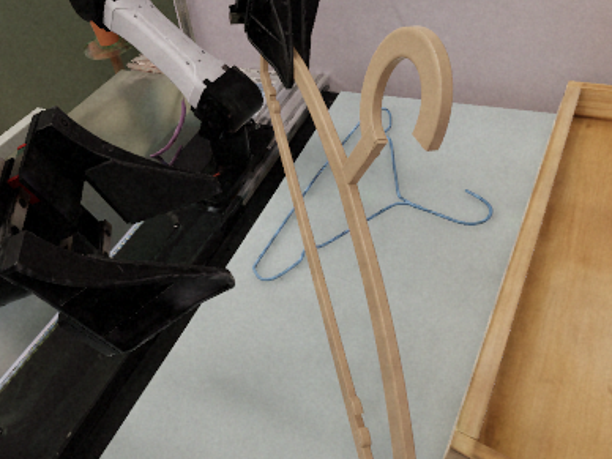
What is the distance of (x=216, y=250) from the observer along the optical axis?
639mm

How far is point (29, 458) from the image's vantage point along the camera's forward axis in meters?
0.428

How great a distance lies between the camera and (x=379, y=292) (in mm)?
304

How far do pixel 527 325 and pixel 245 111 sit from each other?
40.1 centimetres

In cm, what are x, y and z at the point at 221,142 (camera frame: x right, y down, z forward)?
(-13.2, -13.1, 65.7)

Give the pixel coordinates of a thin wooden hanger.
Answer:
[376,78]

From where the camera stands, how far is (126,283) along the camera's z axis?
0.218 m

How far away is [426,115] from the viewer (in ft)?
0.764

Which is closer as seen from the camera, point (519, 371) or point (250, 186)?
point (519, 371)

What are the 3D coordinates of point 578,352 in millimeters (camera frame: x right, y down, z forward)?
(239, 112, 517)

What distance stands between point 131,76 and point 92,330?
925 mm

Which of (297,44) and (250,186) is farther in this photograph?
(250,186)

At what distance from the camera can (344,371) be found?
372 millimetres

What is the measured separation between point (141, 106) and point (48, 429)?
0.661 m

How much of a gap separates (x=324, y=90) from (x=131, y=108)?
0.399 m

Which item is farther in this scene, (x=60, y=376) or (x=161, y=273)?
(x=60, y=376)

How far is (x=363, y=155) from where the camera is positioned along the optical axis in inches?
11.61

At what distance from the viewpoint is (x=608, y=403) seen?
1.593 ft
